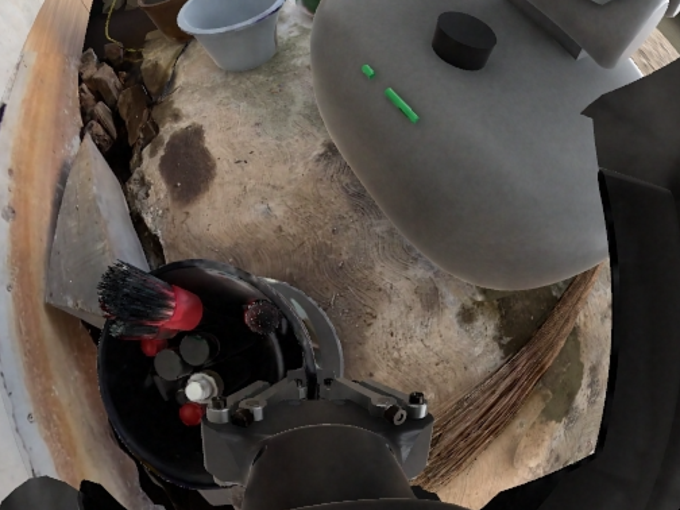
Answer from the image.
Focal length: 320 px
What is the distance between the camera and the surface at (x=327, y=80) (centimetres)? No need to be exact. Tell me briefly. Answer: Looks like 33 centimetres.
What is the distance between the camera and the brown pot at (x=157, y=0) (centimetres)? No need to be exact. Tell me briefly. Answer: Looks like 49 centimetres.
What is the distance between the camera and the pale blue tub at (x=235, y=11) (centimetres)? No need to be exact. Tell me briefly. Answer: Looks like 54 centimetres.
